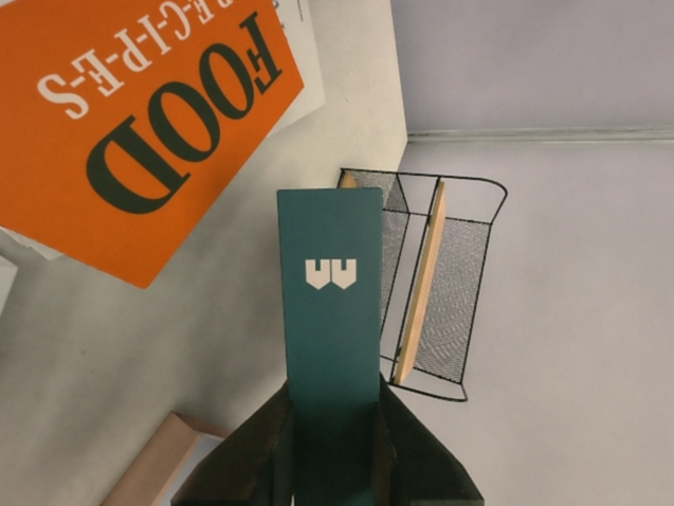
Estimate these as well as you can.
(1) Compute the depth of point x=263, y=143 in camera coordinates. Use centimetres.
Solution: 27.8 cm, roughly.
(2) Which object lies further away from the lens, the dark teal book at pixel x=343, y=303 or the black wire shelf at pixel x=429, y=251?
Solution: The black wire shelf is deeper.
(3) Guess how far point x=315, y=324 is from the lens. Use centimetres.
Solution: Roughly 10.5 cm.
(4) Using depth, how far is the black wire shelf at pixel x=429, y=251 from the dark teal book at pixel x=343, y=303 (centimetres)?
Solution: The distance is about 27.6 cm.
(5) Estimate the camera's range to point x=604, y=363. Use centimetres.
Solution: Somewhere near 43.6 cm.
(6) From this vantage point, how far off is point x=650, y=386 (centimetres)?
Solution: Its depth is about 40.5 cm.
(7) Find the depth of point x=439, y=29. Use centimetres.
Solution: Its depth is about 54.6 cm.
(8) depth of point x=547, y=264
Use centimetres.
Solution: The camera is 53.6 cm from point x=547, y=264.
